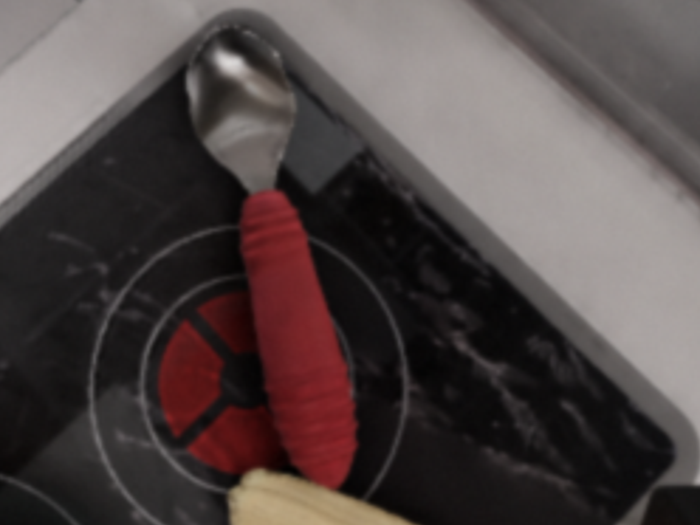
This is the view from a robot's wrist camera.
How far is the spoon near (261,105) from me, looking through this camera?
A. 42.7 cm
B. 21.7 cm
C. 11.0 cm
B.
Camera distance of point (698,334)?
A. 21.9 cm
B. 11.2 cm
A.
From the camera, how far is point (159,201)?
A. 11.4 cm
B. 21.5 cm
B.
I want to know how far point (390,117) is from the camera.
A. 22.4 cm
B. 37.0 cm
A.
